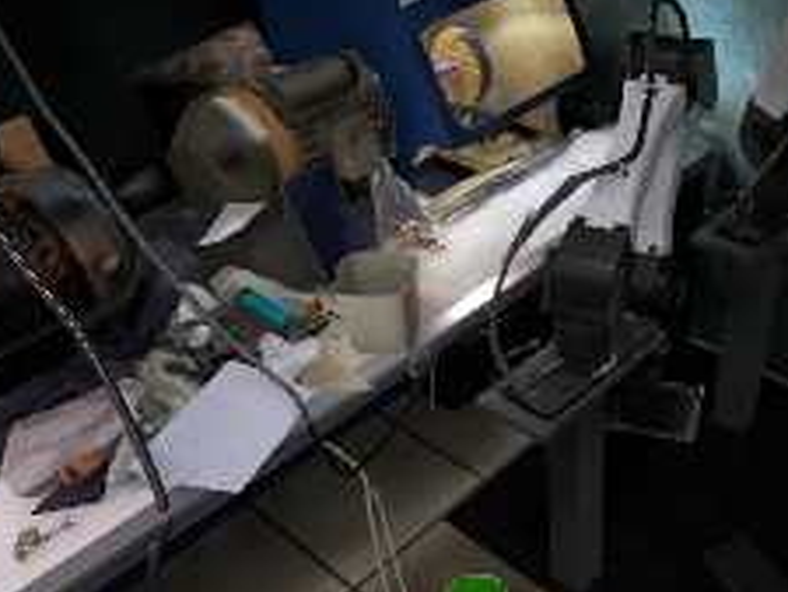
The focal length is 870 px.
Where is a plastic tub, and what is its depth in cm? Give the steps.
Pixel: (369, 320)
Edge pixels: (374, 253), (374, 352)
Size in pixels = 352 - 253 = 99 px
True size ≈ 12.4 cm
Distance from the camera = focal length × true size / size in pixels = 870 × 12.4 / 99 = 109.0 cm
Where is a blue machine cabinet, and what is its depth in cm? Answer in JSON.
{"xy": [530, 29], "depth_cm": 122.0}
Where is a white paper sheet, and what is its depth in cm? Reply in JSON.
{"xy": [201, 439], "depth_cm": 92.9}
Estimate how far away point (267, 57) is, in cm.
129.5
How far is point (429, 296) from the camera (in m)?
1.132
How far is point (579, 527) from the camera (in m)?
1.123
